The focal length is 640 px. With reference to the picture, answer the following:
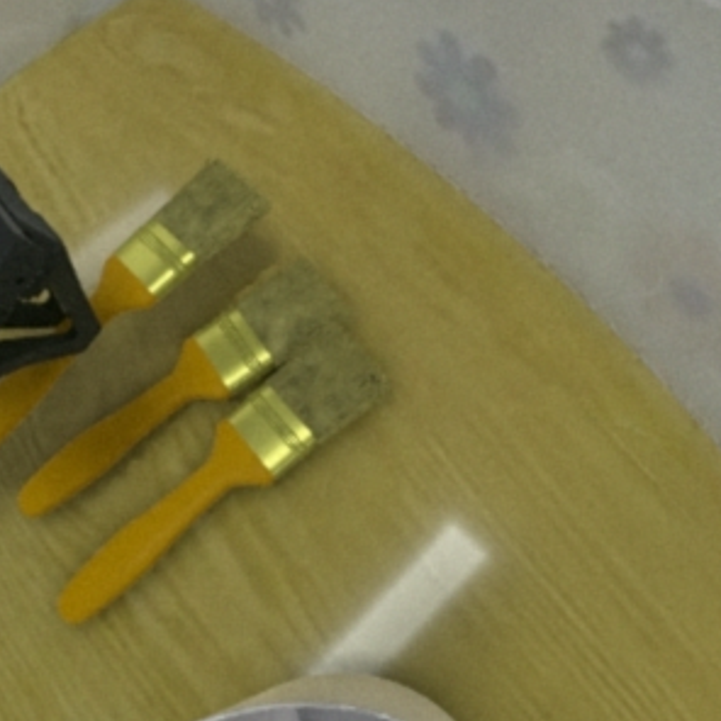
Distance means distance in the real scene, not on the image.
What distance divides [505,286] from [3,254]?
0.22 metres

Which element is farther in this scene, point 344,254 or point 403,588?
point 344,254

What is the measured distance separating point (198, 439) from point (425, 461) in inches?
4.01

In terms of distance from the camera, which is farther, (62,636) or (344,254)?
(344,254)

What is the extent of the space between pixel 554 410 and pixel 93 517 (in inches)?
8.45

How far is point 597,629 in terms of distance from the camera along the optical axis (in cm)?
23.6

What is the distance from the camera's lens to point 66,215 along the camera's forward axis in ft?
1.13

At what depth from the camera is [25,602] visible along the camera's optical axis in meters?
0.26

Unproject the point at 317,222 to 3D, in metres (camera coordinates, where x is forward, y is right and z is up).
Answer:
(0.323, -0.021, 0.071)

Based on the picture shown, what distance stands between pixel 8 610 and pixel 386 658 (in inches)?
7.16

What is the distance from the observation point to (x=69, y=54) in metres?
0.41

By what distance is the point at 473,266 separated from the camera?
1.006ft

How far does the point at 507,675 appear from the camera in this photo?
232mm

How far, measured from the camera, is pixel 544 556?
250 millimetres

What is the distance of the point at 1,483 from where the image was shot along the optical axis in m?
0.28

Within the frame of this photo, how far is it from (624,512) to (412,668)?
0.370ft

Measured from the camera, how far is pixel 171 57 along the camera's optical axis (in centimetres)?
39.2

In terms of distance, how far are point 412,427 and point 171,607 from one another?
0.431 feet

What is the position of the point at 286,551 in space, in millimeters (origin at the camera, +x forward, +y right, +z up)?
(259, -32, -80)

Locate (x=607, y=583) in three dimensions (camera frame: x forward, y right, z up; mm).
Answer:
(243, 105, -90)
